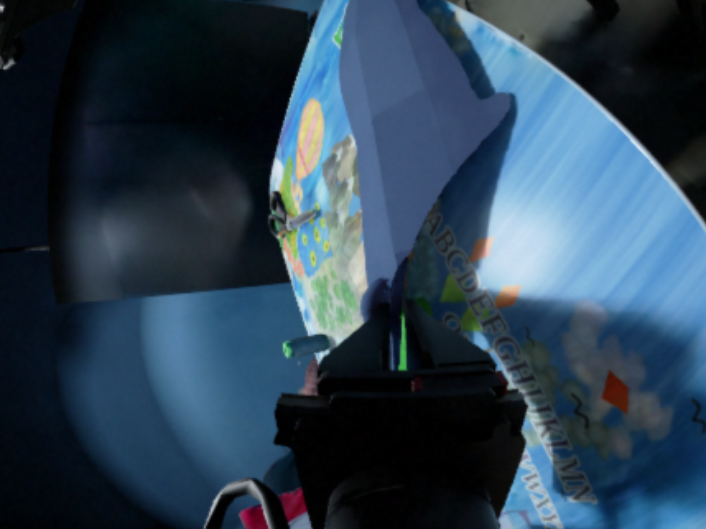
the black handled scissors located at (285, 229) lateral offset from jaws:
Left 13.8 centimeters
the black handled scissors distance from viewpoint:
42.8 centimeters
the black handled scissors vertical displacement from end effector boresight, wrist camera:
Up 2.4 centimeters
